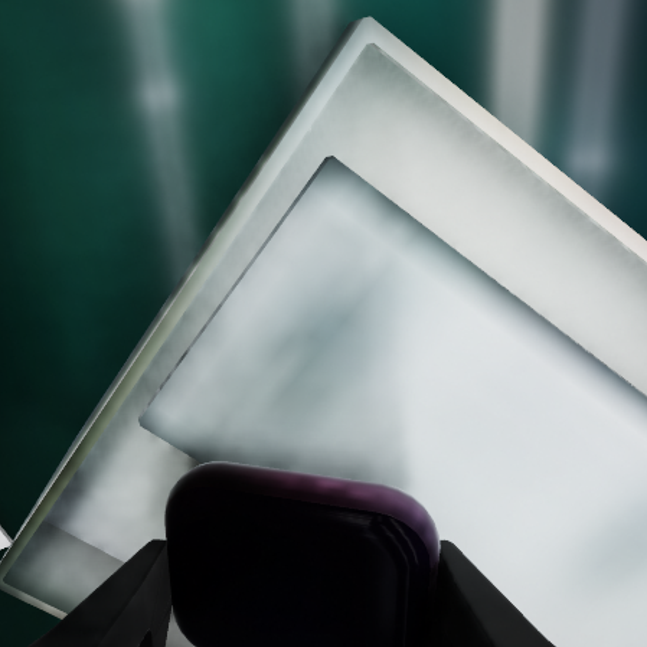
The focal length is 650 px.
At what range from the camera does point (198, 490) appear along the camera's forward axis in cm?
10.3

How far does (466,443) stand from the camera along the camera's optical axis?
0.120 metres

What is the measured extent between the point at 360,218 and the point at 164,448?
0.192 feet

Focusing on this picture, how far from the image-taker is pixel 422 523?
0.099 metres

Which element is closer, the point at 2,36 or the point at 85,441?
the point at 85,441

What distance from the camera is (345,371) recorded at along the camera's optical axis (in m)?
0.115

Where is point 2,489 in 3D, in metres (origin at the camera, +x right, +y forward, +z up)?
(-0.085, 0.167, -0.044)

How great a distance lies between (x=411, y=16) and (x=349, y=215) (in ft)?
0.148

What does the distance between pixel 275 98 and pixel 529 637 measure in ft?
0.334

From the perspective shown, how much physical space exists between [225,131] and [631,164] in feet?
0.266

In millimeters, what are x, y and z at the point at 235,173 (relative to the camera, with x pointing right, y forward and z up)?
(-18, 135, 31)

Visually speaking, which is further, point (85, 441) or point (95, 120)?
point (95, 120)

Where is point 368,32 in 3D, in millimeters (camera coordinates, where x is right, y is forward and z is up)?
(5, 80, 35)

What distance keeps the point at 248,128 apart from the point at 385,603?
9.1 centimetres

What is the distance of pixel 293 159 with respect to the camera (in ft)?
0.338

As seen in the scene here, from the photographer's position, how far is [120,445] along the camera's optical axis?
0.125 metres

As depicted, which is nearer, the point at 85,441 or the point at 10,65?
the point at 85,441

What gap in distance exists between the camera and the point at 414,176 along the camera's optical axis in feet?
0.342

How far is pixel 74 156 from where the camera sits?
0.133 m

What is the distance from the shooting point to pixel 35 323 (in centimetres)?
14.8

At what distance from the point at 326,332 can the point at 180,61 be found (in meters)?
0.060
